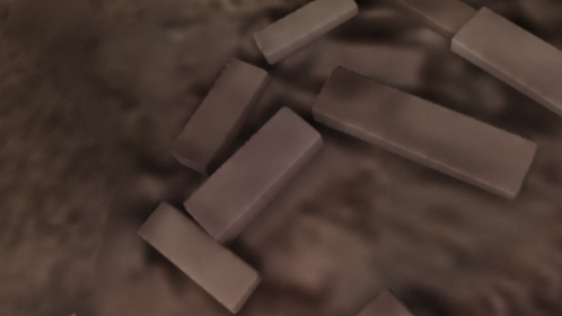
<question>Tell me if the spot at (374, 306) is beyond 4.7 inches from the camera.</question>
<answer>yes</answer>
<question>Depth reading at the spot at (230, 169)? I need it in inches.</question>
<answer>about 13.4 inches</answer>
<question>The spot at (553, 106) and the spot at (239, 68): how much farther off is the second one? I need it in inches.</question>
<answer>about 2.1 inches</answer>
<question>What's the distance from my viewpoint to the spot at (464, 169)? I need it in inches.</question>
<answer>about 12.3 inches</answer>
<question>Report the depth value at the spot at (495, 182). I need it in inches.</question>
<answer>about 12.1 inches</answer>
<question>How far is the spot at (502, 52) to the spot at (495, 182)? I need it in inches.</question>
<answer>about 3.1 inches</answer>
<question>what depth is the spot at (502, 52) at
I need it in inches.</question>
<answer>about 13.2 inches</answer>
